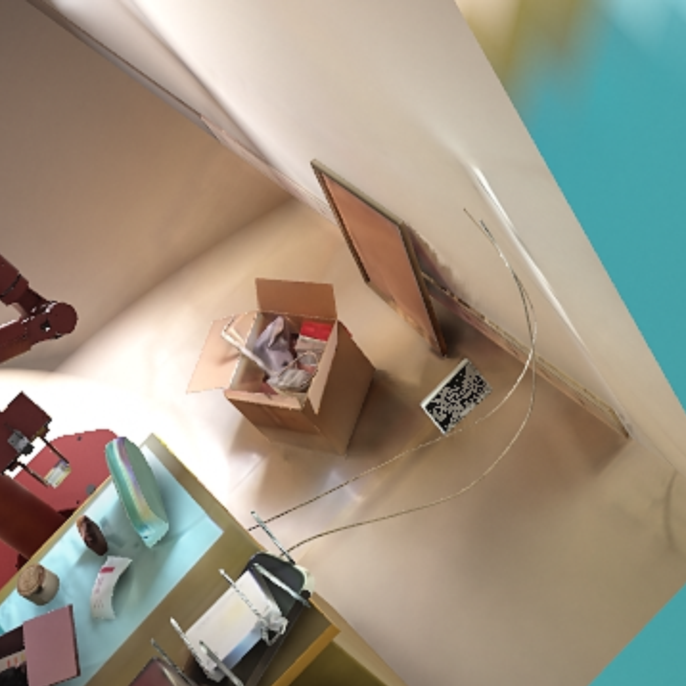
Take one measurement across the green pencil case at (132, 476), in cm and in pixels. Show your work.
Physical size ≈ 20.4 cm
Opposite edges: (118, 437), (157, 541)
Size in the image = √((157 - 118)² + (541 - 437)²) = 111 px
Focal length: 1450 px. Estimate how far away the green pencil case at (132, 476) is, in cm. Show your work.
Distance = focal length · physical size / size in the image = 1450 · 20.4 / 111 = 266.5 cm
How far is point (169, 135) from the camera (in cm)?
444.0
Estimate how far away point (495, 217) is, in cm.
251.6
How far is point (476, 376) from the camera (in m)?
2.205
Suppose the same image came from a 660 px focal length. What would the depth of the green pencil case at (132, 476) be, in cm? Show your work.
Distance = focal length · physical size / size in the image = 660 · 20.4 / 111 = 121.3 cm
